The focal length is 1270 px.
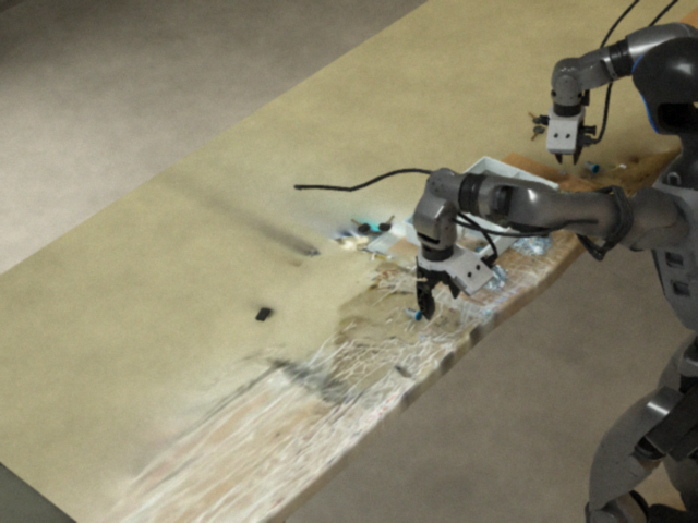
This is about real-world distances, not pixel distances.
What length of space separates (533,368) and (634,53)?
1.150 meters

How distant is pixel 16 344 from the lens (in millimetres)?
2079

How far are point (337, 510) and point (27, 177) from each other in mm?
1439

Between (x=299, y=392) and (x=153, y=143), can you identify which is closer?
(x=299, y=392)

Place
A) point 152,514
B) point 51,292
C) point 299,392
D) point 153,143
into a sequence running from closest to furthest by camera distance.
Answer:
point 152,514 → point 299,392 → point 51,292 → point 153,143

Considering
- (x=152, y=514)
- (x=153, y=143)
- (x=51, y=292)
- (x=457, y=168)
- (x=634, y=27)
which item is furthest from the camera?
(x=153, y=143)

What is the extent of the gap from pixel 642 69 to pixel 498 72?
2.574ft

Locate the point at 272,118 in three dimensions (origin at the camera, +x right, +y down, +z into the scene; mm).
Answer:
(-153, -286, 2541)

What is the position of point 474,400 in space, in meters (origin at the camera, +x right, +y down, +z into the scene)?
(0.296, 0.327, 2.994)

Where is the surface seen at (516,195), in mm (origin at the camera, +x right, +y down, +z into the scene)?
(234, -92, 1782)

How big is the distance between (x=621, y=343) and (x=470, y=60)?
35.18 inches

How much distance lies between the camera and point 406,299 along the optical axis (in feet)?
6.808

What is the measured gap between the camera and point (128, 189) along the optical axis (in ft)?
11.668

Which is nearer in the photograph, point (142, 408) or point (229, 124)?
point (142, 408)

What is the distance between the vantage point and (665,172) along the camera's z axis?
190.7cm

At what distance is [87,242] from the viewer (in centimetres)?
227.8

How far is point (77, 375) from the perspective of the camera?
2.008m

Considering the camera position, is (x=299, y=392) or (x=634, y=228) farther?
(x=299, y=392)

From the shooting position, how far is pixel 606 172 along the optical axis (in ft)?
7.520

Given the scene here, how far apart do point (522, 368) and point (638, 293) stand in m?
0.416

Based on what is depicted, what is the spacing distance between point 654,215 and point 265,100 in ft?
7.238

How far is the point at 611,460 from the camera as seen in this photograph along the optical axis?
7.197ft

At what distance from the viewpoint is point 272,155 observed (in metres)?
2.438
